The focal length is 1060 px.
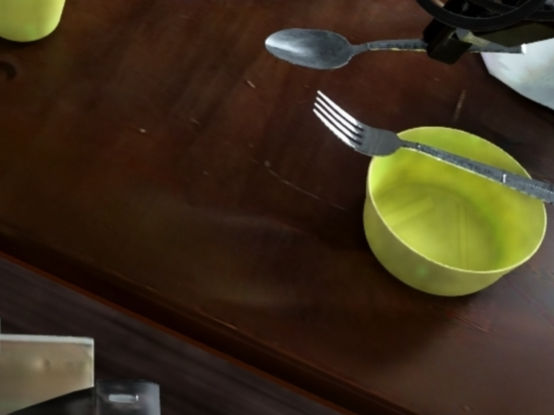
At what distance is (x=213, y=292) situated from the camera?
662 millimetres

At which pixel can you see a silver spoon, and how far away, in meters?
(320, 52), 0.681 meters

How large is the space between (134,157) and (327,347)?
18.5 centimetres

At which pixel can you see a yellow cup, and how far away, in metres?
(33,1), 0.715 metres

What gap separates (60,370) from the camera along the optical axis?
585mm

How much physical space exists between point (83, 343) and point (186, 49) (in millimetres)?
276

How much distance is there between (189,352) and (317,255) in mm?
845

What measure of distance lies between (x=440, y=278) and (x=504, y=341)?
65 mm

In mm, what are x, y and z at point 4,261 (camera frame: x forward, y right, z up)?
(1532, -402, -79)

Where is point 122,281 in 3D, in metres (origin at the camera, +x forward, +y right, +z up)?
(0.651, -0.096, -0.046)

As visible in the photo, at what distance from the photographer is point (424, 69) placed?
32.95 inches

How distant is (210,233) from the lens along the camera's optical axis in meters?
0.690

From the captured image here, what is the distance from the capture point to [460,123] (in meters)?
0.809

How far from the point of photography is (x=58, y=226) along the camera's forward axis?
0.664 metres

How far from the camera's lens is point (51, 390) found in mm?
576

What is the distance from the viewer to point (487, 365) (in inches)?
26.73
